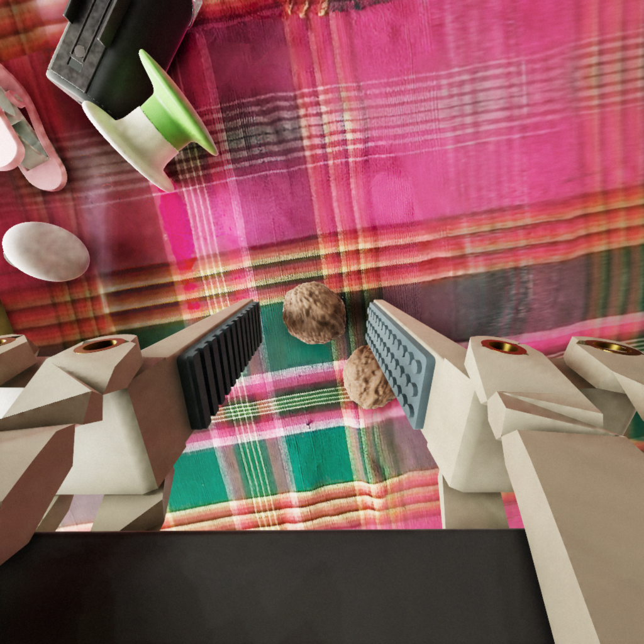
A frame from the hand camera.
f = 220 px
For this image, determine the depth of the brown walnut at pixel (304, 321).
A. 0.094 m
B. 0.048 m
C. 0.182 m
A. 0.094 m
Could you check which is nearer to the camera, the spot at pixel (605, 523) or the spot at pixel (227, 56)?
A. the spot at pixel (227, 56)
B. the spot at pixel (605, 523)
B. the spot at pixel (605, 523)
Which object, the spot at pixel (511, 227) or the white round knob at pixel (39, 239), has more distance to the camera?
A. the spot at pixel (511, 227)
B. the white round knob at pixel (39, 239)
A. the spot at pixel (511, 227)
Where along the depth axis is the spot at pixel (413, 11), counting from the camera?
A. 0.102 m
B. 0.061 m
A. 0.102 m
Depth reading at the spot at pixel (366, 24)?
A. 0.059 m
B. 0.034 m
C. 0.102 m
C. 0.102 m
